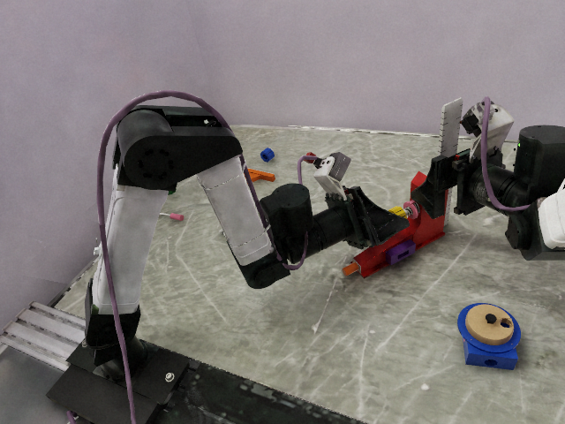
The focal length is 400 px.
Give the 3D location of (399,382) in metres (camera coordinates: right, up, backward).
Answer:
(0.163, -0.238, -0.554)

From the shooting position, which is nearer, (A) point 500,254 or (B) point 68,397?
(B) point 68,397

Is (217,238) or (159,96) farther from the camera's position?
(217,238)

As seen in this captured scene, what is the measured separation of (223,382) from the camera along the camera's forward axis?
1.954 feet

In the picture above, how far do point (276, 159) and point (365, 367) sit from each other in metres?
0.602

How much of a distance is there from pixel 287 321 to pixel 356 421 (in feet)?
0.618

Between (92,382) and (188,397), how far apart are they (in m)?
0.154

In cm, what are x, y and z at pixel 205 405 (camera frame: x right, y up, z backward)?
(-11.2, -27.9, -57.4)

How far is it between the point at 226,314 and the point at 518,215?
469 mm

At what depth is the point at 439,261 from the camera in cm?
70.1

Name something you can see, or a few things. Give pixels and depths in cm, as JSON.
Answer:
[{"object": "tan disc", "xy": [480, 329], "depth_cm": 54.4}, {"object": "notched strip", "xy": [451, 136], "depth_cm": 62.8}, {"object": "purple block", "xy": [406, 246], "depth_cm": 69.8}]

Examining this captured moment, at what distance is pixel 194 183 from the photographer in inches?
39.98

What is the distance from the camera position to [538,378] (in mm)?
528

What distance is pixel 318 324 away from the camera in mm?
645

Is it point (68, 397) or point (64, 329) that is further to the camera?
point (64, 329)

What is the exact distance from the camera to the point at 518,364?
1.792 feet

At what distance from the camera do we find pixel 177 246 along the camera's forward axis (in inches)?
33.18

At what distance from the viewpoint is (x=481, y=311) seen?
56.5 cm
